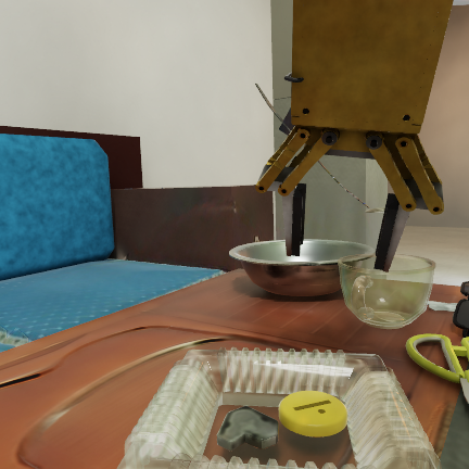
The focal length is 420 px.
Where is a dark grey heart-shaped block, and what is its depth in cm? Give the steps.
Pixel: (235, 430)
Opposite edges: (220, 428), (278, 428)
Span in the image = 278 − 220 = 58 px
Real span ≈ 3.8 cm
Distance = focal length × real span ÷ span in the image = 420 × 3.8 ÷ 58 = 27.5 cm
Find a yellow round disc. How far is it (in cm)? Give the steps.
Pixel: (307, 421)
Opposite edges: (279, 414), (347, 414)
Span in the image = 347 − 279 = 68 px
Real span ≈ 4.6 cm
Distance = focal length × real span ÷ span in the image = 420 × 4.6 ÷ 68 = 28.4 cm
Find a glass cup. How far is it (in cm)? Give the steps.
Pixel: (400, 308)
Opposite edges: (342, 289), (430, 292)
Span in the image = √((430 − 342)² + (292 − 289)²) = 88 px
Real span ≈ 9.6 cm
Distance = focal length × real span ÷ span in the image = 420 × 9.6 ÷ 88 = 45.8 cm
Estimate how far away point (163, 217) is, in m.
1.716
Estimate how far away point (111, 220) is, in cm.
179.8
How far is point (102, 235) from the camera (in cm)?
175.8
